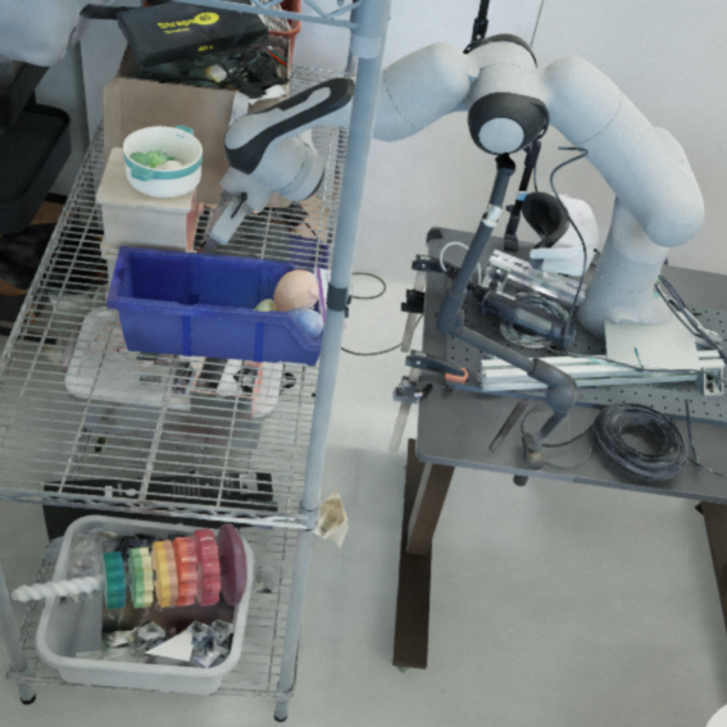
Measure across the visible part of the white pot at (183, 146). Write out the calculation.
Physical size ~ 11.8 cm
Edge pixels: (125, 161), (201, 161)
Size in pixels = 201 - 125 = 76 px
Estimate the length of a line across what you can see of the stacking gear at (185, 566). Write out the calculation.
Physical size ~ 12.4 cm
Edge pixels: (183, 537), (188, 604)
Size in pixels = sqrt((188 - 183)**2 + (604 - 537)**2) = 67 px
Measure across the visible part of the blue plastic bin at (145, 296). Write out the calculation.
Physical size ~ 17.4 cm
Edge pixels: (211, 357), (220, 255)
Size in pixels = sqrt((220 - 211)**2 + (357 - 255)**2) = 102 px
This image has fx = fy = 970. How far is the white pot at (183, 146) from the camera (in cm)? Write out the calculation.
Distance = focal length * physical size / size in pixels = 970 * 11.8 / 76 = 150.6 cm
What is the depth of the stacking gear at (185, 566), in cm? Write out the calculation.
Distance = focal length * physical size / size in pixels = 970 * 12.4 / 67 = 179.5 cm
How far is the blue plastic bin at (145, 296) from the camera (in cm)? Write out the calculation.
Distance = focal length * physical size / size in pixels = 970 * 17.4 / 102 = 165.5 cm
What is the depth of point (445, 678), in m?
2.109
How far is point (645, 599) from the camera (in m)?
2.340
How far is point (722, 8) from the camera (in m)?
2.397
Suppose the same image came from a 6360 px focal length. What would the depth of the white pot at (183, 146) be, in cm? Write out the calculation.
Distance = focal length * physical size / size in pixels = 6360 * 11.8 / 76 = 987.5 cm
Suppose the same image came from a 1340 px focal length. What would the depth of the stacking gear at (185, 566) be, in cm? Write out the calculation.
Distance = focal length * physical size / size in pixels = 1340 * 12.4 / 67 = 248.0 cm
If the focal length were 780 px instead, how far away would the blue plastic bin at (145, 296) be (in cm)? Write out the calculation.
Distance = focal length * physical size / size in pixels = 780 * 17.4 / 102 = 133.1 cm
